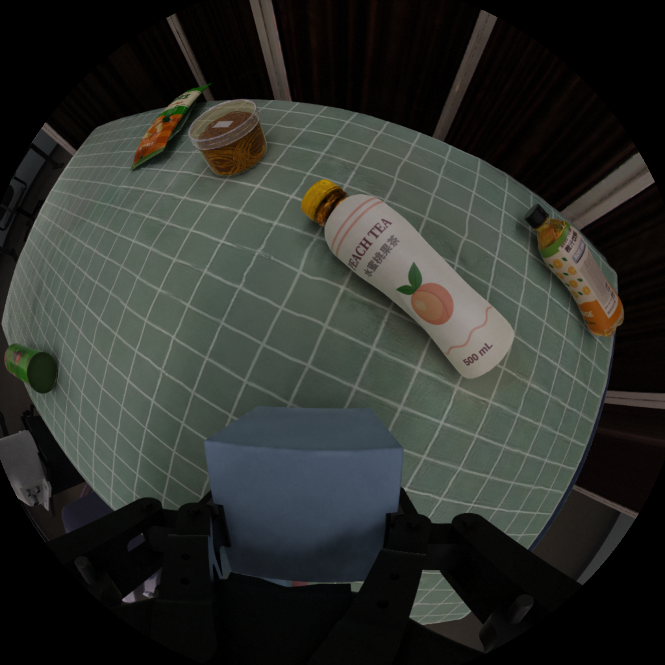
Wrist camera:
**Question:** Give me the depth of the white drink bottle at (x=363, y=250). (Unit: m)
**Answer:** about 0.175 metres

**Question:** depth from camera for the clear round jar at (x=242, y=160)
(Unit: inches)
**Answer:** about 8.7 inches

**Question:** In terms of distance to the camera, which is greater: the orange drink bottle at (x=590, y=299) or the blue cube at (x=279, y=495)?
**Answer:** the orange drink bottle

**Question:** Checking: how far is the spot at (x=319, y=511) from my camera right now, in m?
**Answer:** about 0.070 metres

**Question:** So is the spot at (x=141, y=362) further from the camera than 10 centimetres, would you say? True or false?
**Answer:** true

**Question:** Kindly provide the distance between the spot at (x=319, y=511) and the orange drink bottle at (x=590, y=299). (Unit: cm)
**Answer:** about 35.8 centimetres

